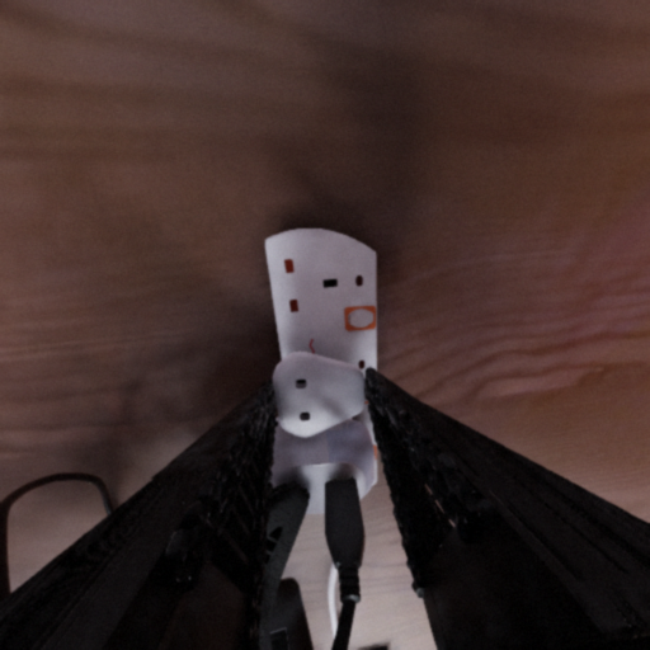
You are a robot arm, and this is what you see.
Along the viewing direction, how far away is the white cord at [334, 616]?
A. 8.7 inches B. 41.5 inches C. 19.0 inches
A.
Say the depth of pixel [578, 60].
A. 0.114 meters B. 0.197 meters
A.
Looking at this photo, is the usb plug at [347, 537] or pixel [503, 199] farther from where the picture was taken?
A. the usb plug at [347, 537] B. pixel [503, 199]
B.
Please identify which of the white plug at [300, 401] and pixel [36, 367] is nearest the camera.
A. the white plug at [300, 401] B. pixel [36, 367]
A.
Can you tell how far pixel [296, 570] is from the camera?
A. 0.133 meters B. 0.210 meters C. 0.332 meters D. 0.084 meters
B.
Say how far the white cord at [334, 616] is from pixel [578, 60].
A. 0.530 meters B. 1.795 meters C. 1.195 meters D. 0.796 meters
A.
